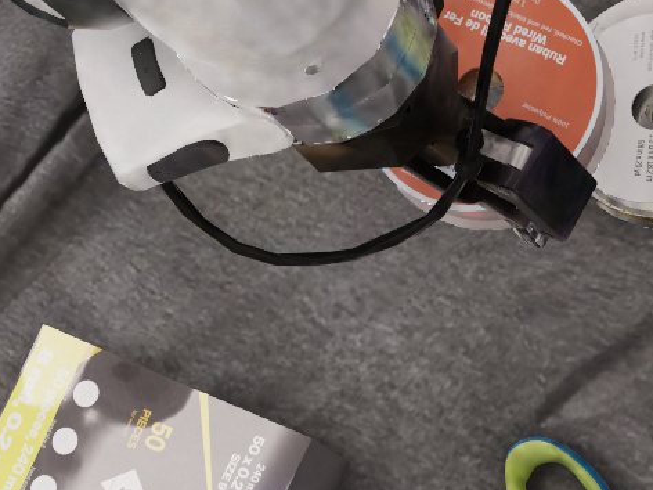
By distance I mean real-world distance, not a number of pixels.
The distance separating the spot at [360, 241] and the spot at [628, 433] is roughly 0.15 m.
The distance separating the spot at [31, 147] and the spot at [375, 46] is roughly 0.40 m.
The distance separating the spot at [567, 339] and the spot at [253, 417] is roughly 0.14 m.
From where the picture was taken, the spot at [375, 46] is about 1.50 m away.
